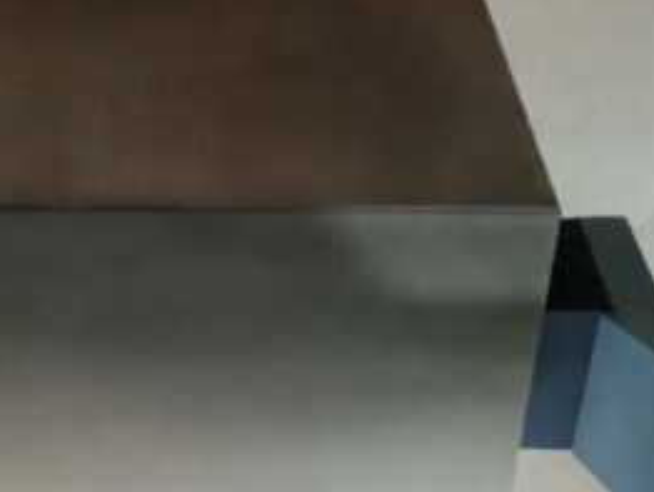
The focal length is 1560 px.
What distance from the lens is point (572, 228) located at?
0.158m

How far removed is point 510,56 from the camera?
0.276 metres

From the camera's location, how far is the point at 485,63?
0.146m

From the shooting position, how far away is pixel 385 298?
0.132 meters

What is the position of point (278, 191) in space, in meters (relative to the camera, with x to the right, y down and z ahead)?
(-0.004, -0.004, 0.127)

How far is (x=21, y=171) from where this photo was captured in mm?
127

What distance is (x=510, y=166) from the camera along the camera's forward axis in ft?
0.436

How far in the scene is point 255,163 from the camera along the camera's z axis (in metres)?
0.130

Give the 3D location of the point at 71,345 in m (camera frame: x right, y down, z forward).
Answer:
(-0.022, 0.009, 0.132)

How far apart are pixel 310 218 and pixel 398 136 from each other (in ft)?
0.045

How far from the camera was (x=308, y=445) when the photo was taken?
0.142 meters

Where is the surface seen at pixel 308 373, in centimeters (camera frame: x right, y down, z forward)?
(-0.2, 1.1, 13.7)

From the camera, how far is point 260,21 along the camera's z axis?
0.150 meters
